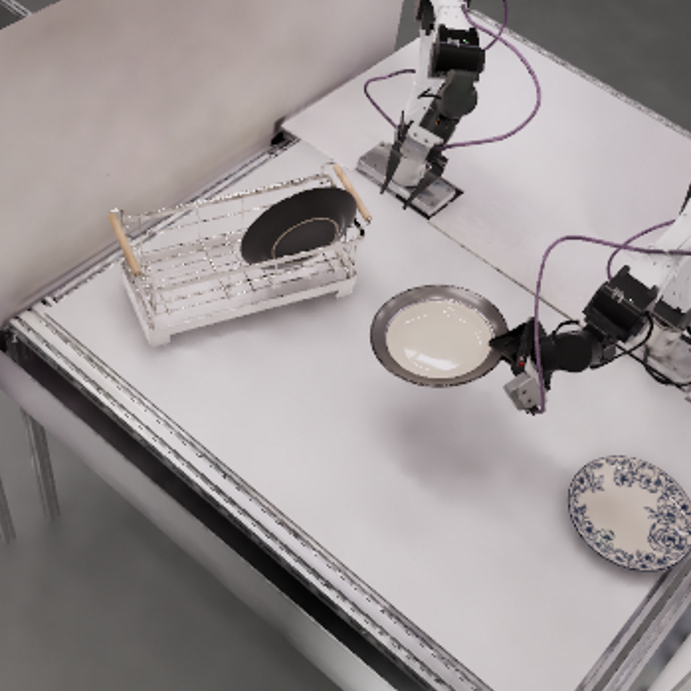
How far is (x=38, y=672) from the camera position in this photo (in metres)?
2.265

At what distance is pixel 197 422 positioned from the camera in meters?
1.810

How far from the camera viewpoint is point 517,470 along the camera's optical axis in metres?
1.829

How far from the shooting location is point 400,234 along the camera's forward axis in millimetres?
2155

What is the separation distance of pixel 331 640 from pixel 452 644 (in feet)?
0.610

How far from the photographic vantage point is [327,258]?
80.88 inches

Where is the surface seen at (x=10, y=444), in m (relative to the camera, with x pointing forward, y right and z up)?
(2.611, -0.833, -0.246)

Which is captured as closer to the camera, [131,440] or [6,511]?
[131,440]

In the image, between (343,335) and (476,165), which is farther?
(476,165)

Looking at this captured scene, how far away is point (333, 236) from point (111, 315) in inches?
17.01

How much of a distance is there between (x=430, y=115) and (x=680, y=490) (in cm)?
76.3

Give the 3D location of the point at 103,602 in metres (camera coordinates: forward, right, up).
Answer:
(2.382, -0.550, -0.586)

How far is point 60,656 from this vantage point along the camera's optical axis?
229.3 cm

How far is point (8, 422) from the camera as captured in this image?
8.693ft

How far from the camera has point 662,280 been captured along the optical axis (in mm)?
1547

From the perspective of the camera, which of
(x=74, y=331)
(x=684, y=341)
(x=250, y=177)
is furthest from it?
(x=250, y=177)

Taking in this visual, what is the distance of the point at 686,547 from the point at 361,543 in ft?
1.770

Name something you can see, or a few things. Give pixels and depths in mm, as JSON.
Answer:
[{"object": "plate", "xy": [428, 345], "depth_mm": 1744}, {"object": "wire dish rack", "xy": [296, 256], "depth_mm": 1870}]
